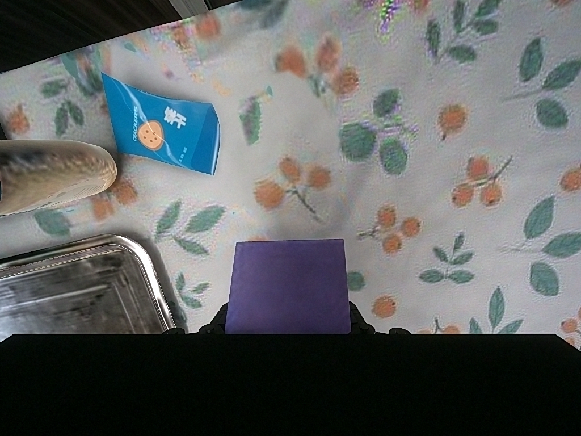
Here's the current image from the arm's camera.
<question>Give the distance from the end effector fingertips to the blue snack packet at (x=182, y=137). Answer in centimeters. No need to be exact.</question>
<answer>17 centimetres</answer>
